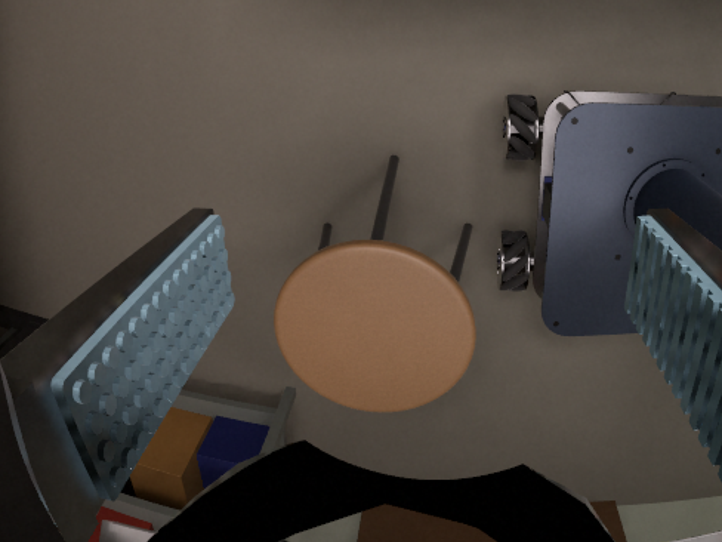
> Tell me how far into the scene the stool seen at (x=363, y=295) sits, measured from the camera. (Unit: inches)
35.1 in
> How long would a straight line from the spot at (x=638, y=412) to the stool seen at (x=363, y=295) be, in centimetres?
110.4 cm
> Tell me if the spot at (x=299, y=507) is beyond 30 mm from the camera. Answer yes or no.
no
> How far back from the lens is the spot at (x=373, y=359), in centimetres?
94.7 cm
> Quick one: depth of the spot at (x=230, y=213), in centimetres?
139.4 cm
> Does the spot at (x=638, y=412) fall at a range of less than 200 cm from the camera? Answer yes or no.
yes
